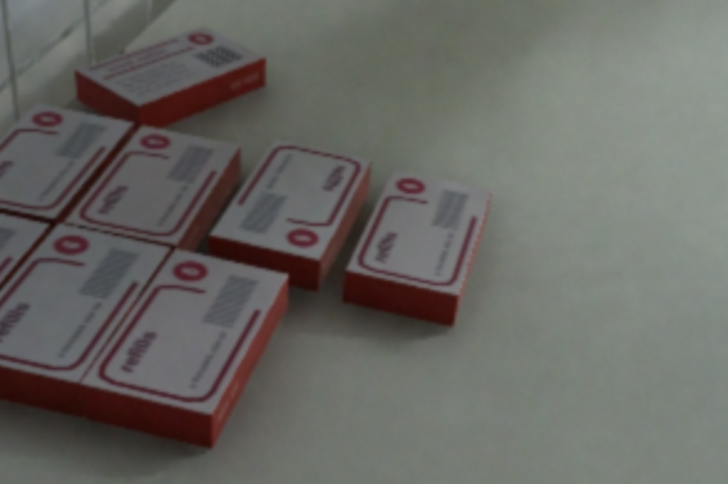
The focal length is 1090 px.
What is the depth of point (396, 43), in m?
0.50
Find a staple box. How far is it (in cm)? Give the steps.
Location: (192, 328)
Opposite edges: (127, 315), (248, 379)
Apparent size = √((248 − 127)² + (379 − 315)²) = 137 px
True size ≈ 3.9 cm
Depth = focal length × true size / apparent size = 1090 × 3.9 / 137 = 31.0 cm
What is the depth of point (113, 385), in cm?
28.7
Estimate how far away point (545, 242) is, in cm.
39.1
